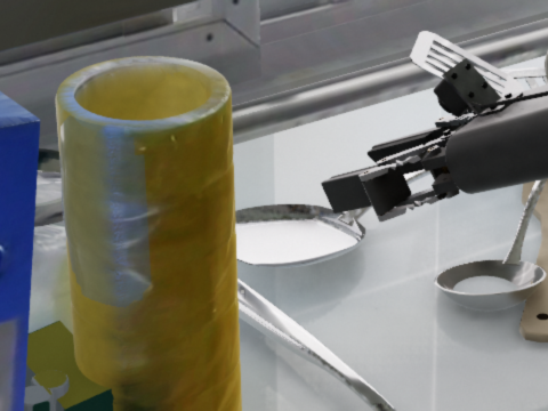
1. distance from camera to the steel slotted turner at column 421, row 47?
1.75 m
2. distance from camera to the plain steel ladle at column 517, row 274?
1.61 m
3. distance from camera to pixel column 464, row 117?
1.46 m
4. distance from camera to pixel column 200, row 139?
1.23 m
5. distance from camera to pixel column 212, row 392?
1.32 m
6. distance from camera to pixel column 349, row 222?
1.67 m
